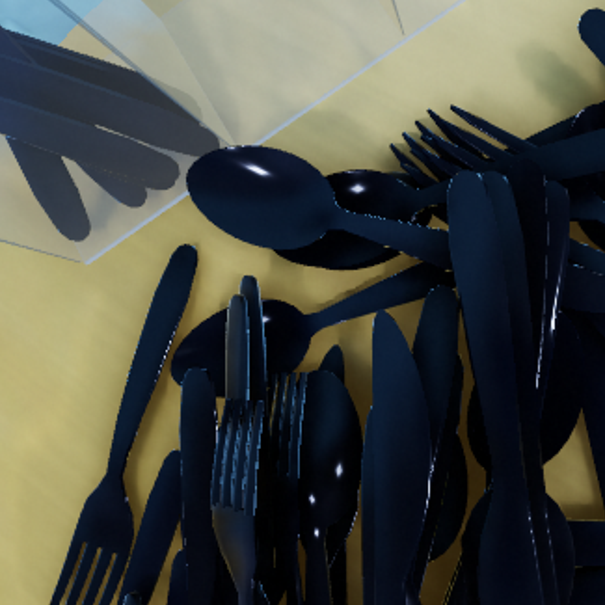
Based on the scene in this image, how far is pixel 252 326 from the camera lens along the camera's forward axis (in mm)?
196

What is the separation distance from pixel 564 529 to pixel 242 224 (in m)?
0.135

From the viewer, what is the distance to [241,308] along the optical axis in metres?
0.195

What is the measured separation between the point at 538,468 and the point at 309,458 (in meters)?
0.070

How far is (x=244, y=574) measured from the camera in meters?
0.175

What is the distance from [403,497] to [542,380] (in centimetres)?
5.2

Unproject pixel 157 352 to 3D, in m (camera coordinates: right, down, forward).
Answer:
(-0.048, 0.018, 0.221)

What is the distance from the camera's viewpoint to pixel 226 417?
189 millimetres

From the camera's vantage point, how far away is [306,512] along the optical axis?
18.3cm

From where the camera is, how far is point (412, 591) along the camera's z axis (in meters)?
0.161

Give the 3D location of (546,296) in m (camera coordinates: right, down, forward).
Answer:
(0.070, -0.002, 0.155)

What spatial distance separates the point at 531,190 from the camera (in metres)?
0.154

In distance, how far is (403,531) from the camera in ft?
0.521
